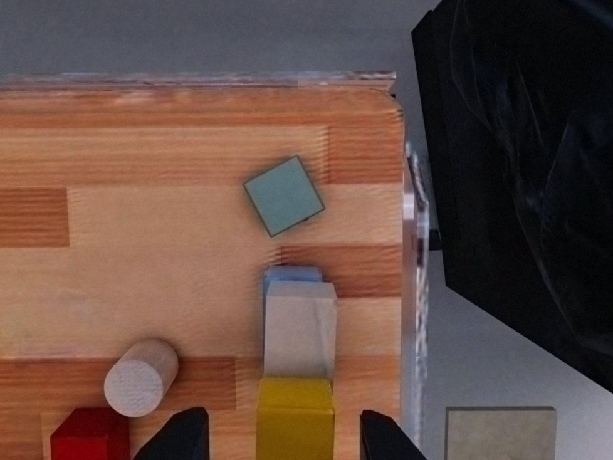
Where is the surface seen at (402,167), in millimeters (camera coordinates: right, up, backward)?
(49, 32, -256)

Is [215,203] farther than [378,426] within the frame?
Yes

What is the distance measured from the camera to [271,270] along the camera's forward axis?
0.810ft

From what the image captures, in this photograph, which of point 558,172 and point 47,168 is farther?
point 558,172

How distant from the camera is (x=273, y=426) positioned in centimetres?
18.0

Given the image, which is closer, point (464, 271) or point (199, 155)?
point (199, 155)

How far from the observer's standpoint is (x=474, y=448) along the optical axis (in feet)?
2.724

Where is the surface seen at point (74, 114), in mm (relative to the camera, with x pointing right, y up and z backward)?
(-117, 58, -251)

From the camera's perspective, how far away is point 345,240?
26.0 cm

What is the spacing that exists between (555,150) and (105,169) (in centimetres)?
28.0

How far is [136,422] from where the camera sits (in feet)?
0.886

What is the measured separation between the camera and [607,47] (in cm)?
26.7

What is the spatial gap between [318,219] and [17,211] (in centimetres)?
15.5

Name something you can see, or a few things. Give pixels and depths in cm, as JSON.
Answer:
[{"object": "yellow block", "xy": [284, 437], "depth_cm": 18.0}, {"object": "green block", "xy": [293, 202], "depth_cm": 22.8}, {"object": "cylinder", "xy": [157, 372], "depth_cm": 23.5}]

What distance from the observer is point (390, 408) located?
271 mm

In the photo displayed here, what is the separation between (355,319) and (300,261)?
43 millimetres

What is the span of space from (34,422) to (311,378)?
16.7cm

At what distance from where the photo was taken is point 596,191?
29.7 cm
